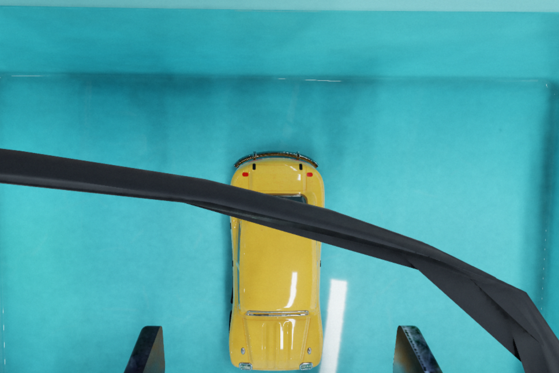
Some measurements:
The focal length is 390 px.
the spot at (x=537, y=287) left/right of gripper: Right.
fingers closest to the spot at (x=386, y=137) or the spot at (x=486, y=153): The spot at (x=386, y=137).
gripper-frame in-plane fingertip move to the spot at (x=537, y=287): Right by 0.15 m and down by 0.02 m.
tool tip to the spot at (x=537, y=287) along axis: 0.06 m.
